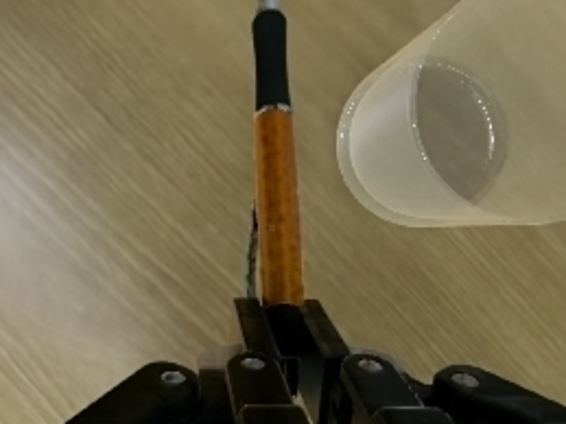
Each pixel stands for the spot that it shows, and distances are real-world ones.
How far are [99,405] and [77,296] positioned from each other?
0.176 m

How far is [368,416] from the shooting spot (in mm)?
115

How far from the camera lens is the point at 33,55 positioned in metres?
0.268

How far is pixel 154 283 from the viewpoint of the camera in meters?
0.275

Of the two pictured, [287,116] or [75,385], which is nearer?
[287,116]

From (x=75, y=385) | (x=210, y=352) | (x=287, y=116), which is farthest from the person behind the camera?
(x=75, y=385)

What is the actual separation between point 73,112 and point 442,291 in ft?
0.658

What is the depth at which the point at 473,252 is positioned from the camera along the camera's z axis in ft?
1.012

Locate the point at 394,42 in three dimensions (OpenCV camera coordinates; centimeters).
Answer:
(4.8, -7.9, 30.4)

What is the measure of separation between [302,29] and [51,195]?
145mm

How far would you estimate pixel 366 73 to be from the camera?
30.1 centimetres

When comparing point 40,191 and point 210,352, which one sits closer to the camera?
point 210,352

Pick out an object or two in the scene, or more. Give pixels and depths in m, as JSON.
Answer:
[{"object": "translucent cup", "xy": [512, 75], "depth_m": 0.283}]

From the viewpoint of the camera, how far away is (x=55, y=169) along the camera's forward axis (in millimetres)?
267

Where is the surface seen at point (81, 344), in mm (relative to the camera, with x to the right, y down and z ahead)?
(-100, 65, 266)

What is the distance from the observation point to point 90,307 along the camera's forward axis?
0.879 ft

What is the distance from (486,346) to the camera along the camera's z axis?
0.308 metres
